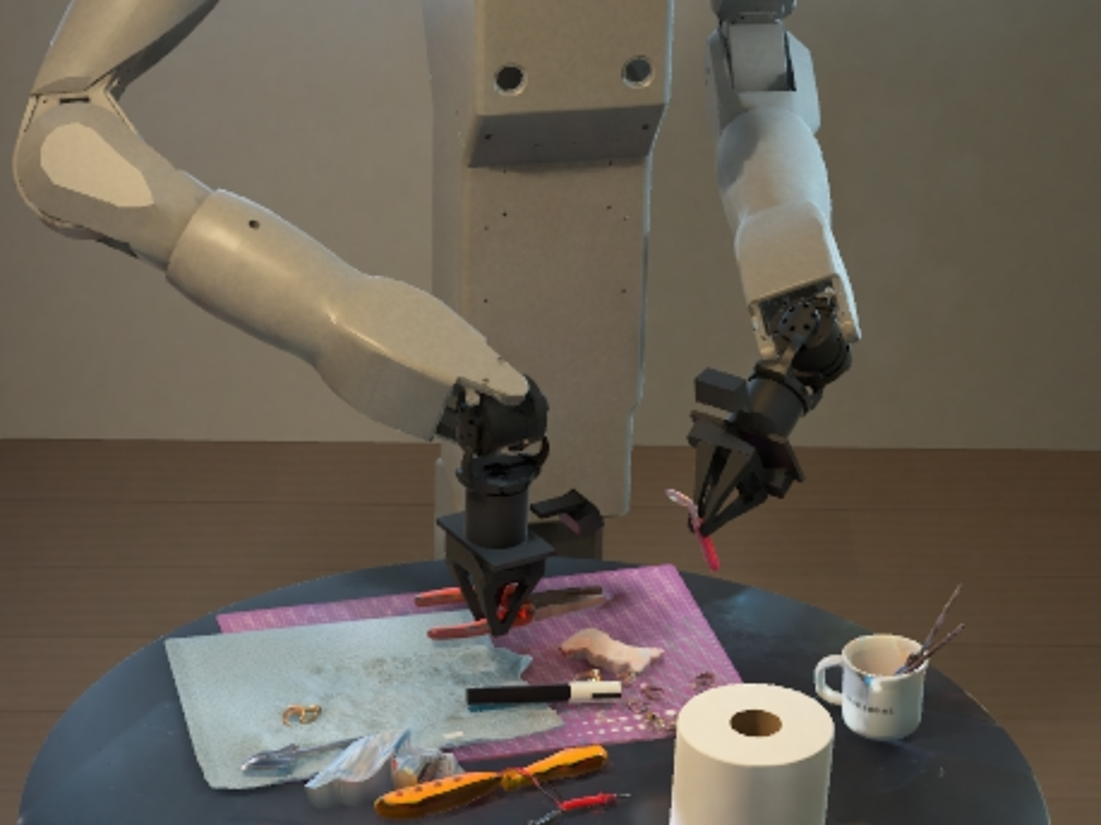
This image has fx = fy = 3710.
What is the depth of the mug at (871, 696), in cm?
352.8
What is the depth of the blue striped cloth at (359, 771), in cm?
331.2
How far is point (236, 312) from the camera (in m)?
3.261
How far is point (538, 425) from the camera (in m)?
3.265
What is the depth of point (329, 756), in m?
3.296
